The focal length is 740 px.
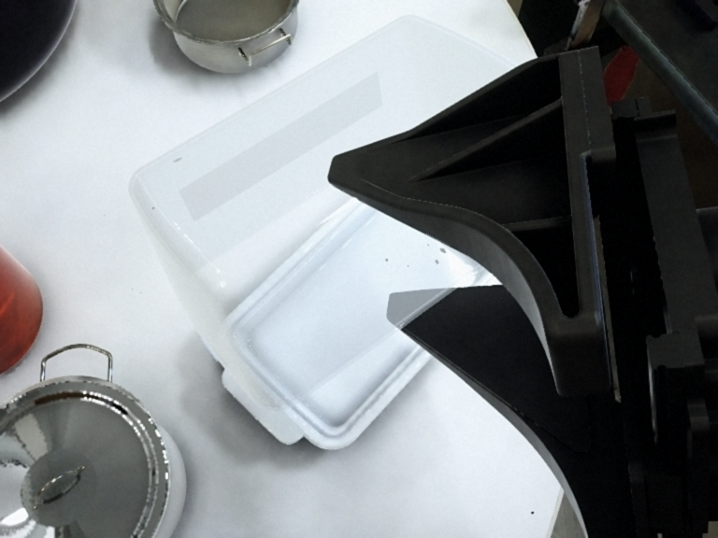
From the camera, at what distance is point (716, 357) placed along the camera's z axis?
0.511ft

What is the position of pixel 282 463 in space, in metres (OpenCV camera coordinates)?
(-0.042, 0.109, 0.413)

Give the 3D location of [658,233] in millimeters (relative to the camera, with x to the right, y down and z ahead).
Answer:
(71, -8, 175)

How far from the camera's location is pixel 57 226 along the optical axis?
466 millimetres

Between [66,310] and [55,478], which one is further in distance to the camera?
[66,310]

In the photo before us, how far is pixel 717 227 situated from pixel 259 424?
0.972 feet

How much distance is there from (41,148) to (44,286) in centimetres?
9.8

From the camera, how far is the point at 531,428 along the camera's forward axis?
231 mm

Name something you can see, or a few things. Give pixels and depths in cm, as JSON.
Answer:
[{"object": "small steel pot", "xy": [173, 510], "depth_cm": 38.3}]

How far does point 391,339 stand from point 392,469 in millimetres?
74

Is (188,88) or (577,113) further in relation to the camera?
(188,88)

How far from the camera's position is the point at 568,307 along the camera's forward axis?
0.530 feet

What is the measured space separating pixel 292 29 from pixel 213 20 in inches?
2.38

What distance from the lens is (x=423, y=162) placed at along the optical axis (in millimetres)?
218

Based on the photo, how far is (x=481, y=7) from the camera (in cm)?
53.2

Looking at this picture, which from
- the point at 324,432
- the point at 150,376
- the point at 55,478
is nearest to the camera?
the point at 55,478

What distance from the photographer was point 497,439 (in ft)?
1.374

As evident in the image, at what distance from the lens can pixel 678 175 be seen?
0.611ft
